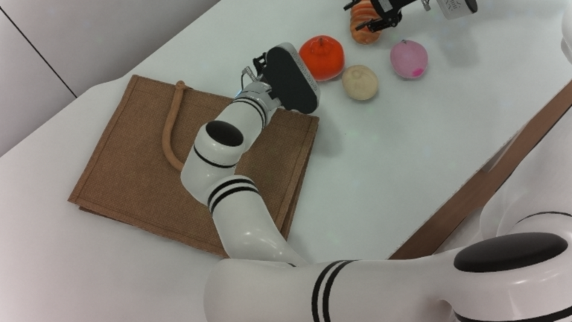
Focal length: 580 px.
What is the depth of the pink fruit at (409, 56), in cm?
100.7
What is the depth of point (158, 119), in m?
1.01
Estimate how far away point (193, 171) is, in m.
0.68
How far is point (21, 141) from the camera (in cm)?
105.3
